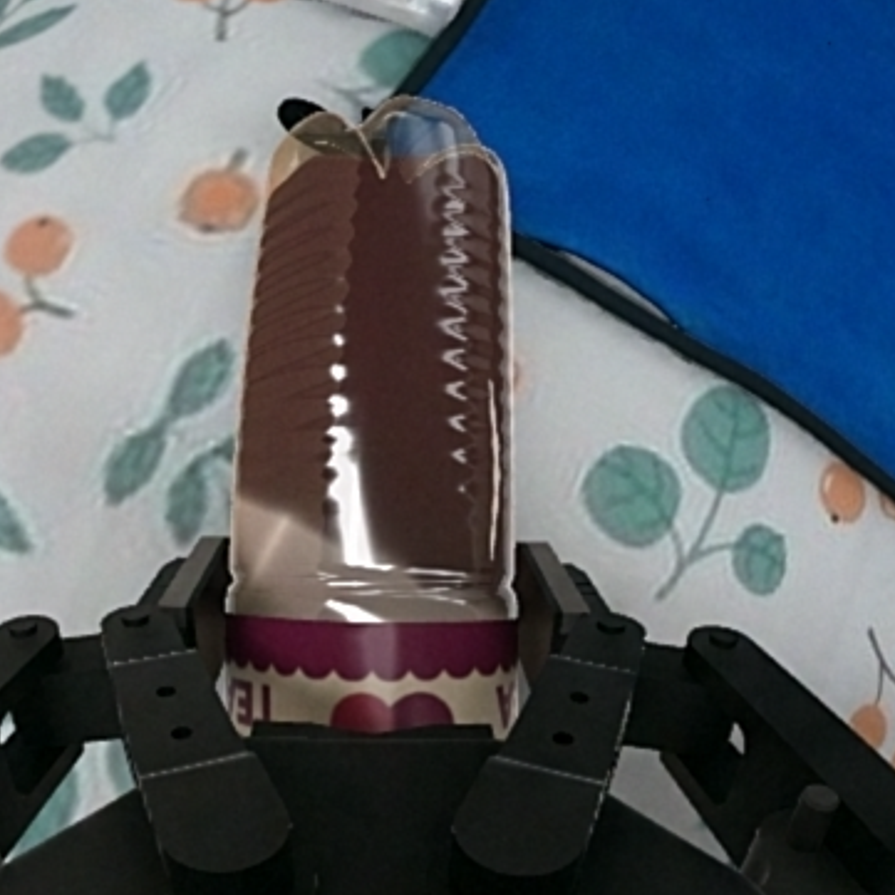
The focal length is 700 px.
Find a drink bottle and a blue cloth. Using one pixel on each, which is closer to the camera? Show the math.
Drink bottle: pixel (397, 561), depth: about 12.2 cm
Blue cloth: pixel (730, 140), depth: about 21.0 cm
Compare the depths: 12.2 < 21.0
Answer: drink bottle
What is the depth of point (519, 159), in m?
0.203
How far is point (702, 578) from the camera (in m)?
0.202
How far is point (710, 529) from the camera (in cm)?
20.3
